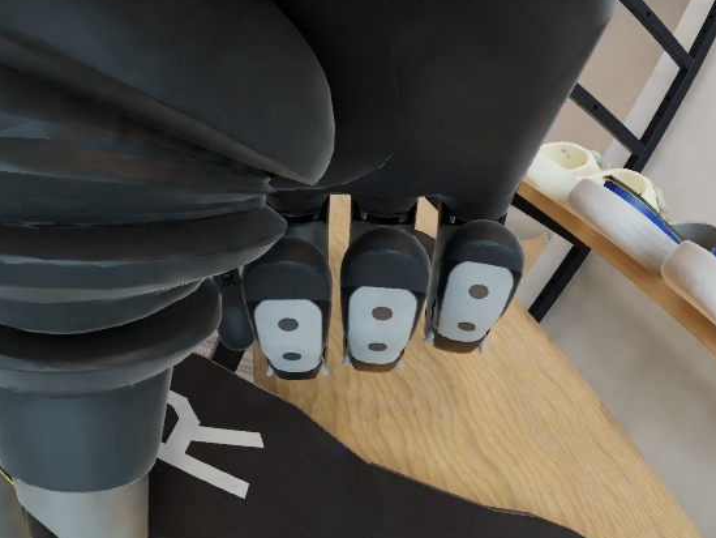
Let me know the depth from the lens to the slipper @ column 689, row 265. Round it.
Approximately 23 cm.
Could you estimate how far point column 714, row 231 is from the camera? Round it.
About 37 cm.
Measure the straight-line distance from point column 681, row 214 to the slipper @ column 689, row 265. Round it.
Around 48 cm, point to point.
